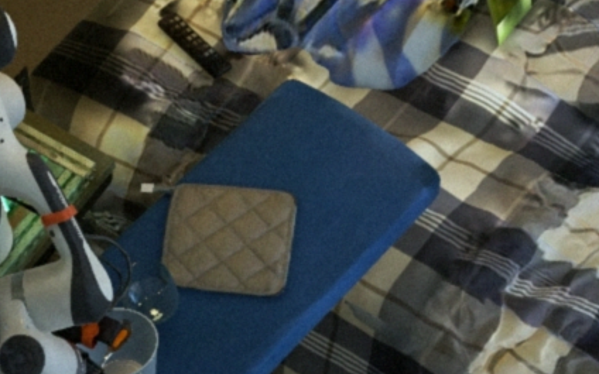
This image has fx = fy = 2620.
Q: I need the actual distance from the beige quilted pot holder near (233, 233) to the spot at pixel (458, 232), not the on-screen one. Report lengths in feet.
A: Approx. 1.4 ft
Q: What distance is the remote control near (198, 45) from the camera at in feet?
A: Approx. 15.6 ft
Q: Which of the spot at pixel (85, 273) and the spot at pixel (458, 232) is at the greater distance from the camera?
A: The spot at pixel (458, 232)
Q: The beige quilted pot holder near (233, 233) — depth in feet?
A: Approx. 14.3 ft
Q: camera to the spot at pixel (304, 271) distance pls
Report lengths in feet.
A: Approx. 14.2 ft
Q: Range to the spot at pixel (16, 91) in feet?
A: Approx. 13.6 ft
